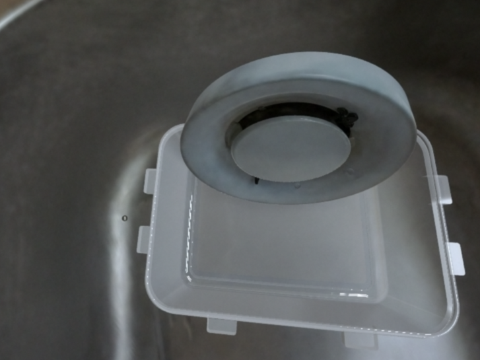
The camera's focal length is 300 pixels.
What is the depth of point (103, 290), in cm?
24.5
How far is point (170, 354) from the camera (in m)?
0.237
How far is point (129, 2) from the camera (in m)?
0.161
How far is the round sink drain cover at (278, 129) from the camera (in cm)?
16.3
